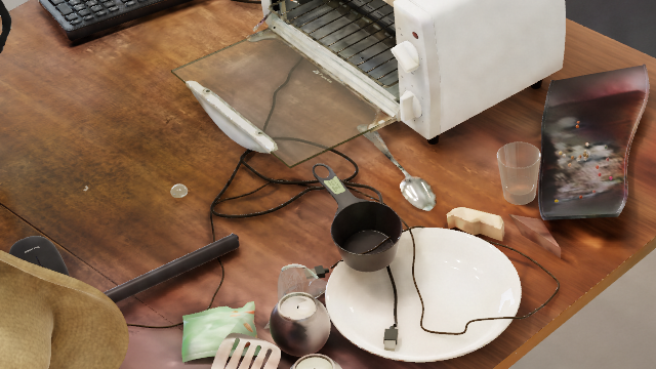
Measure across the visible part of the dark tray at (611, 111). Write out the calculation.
Actual size ≈ 11.1 cm
Opposite edges: (541, 139), (631, 143)
Size in the image = √((631 - 541)² + (143 - 139)²) = 90 px
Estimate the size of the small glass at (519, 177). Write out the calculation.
Actual size ≈ 7.7 cm
Opposite edges: (519, 141), (519, 204)
Size in the image = 204 - 141 = 63 px
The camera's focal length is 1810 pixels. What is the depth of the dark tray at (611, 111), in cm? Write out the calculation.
Depth = focal length · actual size / size in the image = 1810 · 11.1 / 90 = 223.2 cm
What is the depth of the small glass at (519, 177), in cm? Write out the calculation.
Depth = focal length · actual size / size in the image = 1810 · 7.7 / 63 = 221.2 cm
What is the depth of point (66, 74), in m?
2.484
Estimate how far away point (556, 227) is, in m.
2.156
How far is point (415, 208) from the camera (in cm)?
220.3
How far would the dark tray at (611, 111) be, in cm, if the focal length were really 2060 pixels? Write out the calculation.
Depth = focal length · actual size / size in the image = 2060 · 11.1 / 90 = 254.1 cm
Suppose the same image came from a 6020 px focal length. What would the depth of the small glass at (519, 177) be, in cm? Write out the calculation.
Depth = focal length · actual size / size in the image = 6020 · 7.7 / 63 = 735.8 cm
